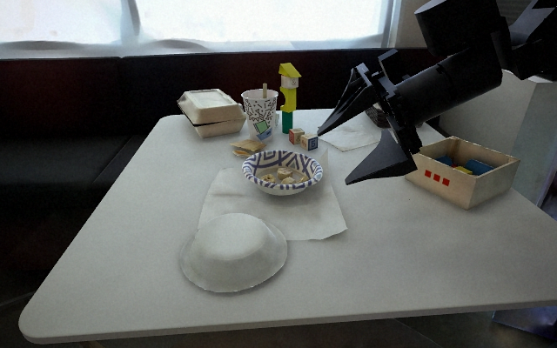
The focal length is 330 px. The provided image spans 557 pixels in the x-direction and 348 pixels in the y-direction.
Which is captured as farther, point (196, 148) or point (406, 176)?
point (196, 148)

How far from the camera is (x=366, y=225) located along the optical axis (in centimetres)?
53.2

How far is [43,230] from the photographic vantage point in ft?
4.466

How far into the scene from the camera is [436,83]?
0.380 metres

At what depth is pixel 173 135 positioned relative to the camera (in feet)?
2.906

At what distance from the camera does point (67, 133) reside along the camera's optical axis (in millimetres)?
1583

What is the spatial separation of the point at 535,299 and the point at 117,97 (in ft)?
5.283

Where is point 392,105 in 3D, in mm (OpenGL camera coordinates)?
(128, 77, -374)

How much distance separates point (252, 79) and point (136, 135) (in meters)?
0.615

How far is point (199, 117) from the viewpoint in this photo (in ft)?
2.687

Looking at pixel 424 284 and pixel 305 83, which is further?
pixel 305 83

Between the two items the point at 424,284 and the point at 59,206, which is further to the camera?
the point at 59,206

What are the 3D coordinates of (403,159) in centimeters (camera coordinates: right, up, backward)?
(15.1, 1.7, -40.3)

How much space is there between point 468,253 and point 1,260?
5.769ft

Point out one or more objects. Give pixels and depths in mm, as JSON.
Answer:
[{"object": "patterned paper dish", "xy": [250, 169], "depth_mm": 633}, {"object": "paper cup", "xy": [260, 108], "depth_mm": 779}, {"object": "takeout container", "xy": [214, 110], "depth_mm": 834}, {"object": "yellow block", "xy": [289, 108], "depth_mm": 838}, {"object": "wooden box", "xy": [497, 183], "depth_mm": 578}]

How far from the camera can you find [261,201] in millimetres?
593

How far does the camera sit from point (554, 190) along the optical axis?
3.027ft

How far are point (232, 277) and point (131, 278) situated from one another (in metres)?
0.137
